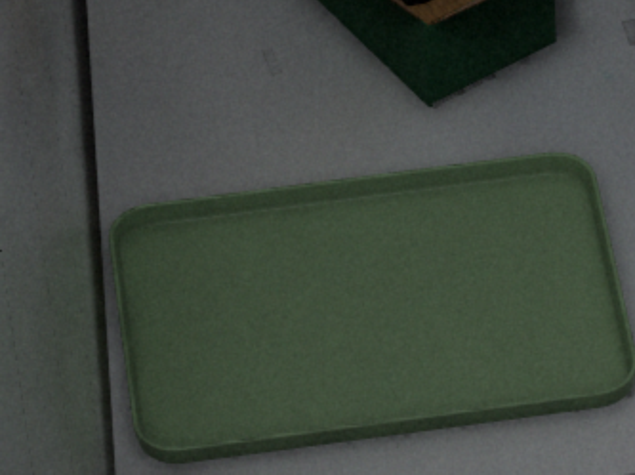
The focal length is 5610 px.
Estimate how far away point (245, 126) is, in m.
4.408
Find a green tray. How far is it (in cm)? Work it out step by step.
Pixel: (538, 292)
Opposite edges: (122, 339), (617, 273)
Size in pixels = sqrt((617 - 122)^2 + (339 - 273)^2) = 499 px
True size ≈ 37.9 cm
Depth = focal length * true size / size in pixels = 5610 * 37.9 / 499 = 426.1 cm
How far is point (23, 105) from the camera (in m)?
3.241
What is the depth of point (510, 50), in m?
4.443
